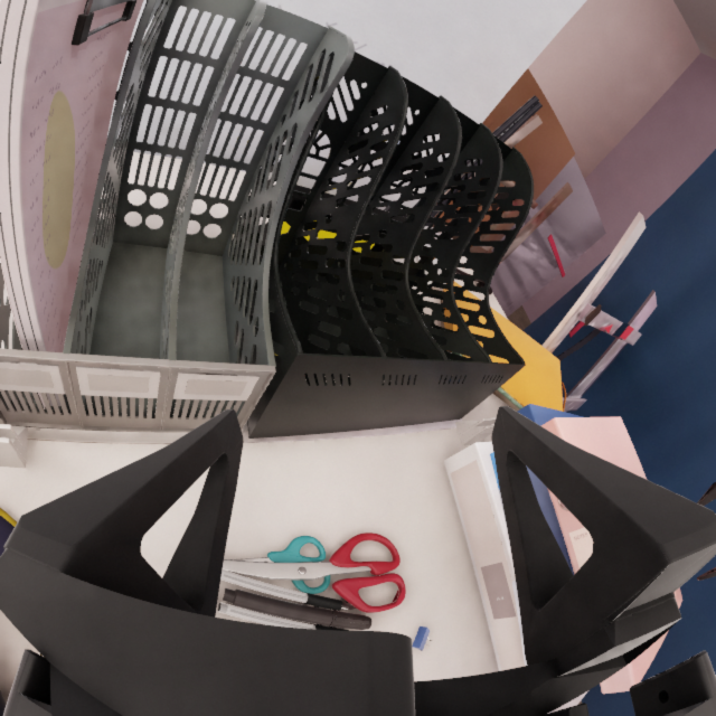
(1) Tell me how far it is between the black file organizer located at (403,361) and the black marker located at (248,604).
[a] 11.3 cm
[b] 53.7 cm
[c] 24.6 cm
[d] 5.2 cm
Solution: c
(2) Tell me how far it is between the red-handled scissors located at (291,571) and the grey file organizer located at (157,308).
[a] 30.3 cm
[b] 6.9 cm
[c] 14.5 cm
[d] 3.3 cm
Solution: a
(3) Tell me how far it is between the pen located at (278,592) and the surface at (516,40).
[a] 58.6 cm
[b] 92.8 cm
Solution: b
(4) Tell me how far it is between the surface at (200,566) and the surface at (346,111).
[a] 41.8 cm
[b] 85.7 cm
[c] 175.6 cm
[d] 359.8 cm
Solution: a
(5) Tell me how far it is between the surface at (435,27) and the surface at (399,410).
[a] 64.3 cm
[b] 22.2 cm
[c] 37.7 cm
[d] 109.4 cm
Solution: a
(6) Tell me how far it is between the surface at (417,326) and the surface at (398,25).
[a] 52.9 cm
[b] 110.9 cm
[c] 232.2 cm
Solution: a
(7) In this picture, how far from the camera is the surface at (200,566)?
[a] 5.8 cm
[b] 8.6 cm
Solution: b
(8) Find the distance between the red-handled scissors located at (291,571) and the camera.
[a] 60.0 cm
[b] 28.2 cm
Solution: b
